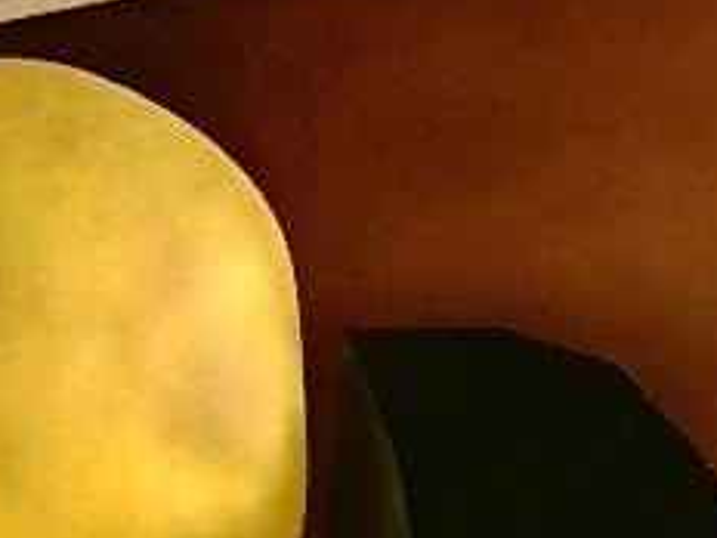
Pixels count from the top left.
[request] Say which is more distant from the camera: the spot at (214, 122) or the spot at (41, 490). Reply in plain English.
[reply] The spot at (214, 122), it's more distant.
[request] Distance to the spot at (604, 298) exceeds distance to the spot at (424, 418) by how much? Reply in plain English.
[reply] Roughly 2.6 centimetres.
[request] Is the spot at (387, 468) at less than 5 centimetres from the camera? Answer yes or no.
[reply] No.
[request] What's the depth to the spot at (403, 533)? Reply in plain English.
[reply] Around 10.0 centimetres.
